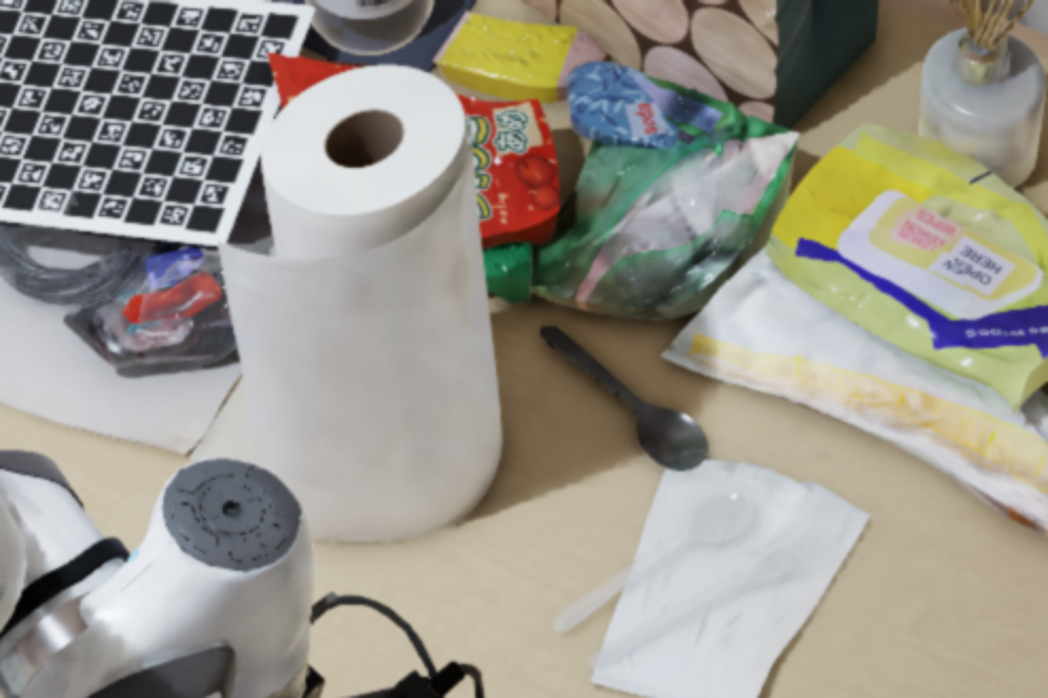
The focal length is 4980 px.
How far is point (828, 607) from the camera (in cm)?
287.1
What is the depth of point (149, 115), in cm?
307.5
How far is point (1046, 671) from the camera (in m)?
2.832
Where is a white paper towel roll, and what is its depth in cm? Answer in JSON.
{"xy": [380, 374], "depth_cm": 278.5}
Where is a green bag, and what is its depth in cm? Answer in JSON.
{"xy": [709, 206], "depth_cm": 298.7}
